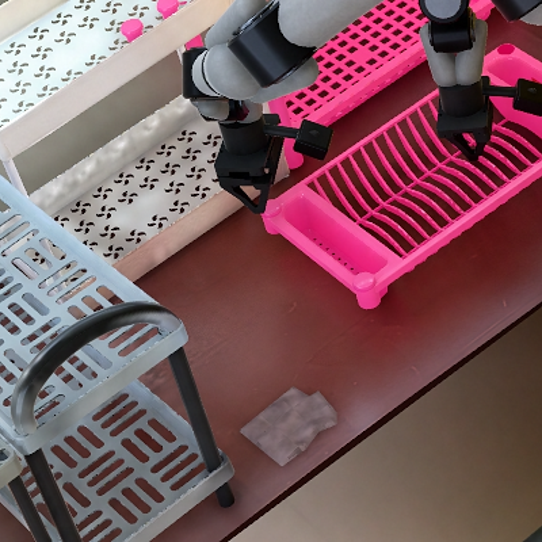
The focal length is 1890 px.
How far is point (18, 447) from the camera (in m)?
1.957
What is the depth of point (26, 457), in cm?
197.8
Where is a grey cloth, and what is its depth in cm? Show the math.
Position in the image: (285, 441)
Endpoints: (260, 449), (323, 397)
Size in pixels = √((323 − 260)² + (449 − 397)²) = 82 px
Real size ≈ 10.3 cm
Distance = focal length × real size ÷ size in pixels = 1890 × 10.3 ÷ 82 = 237.4 cm
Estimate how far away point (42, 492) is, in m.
2.017
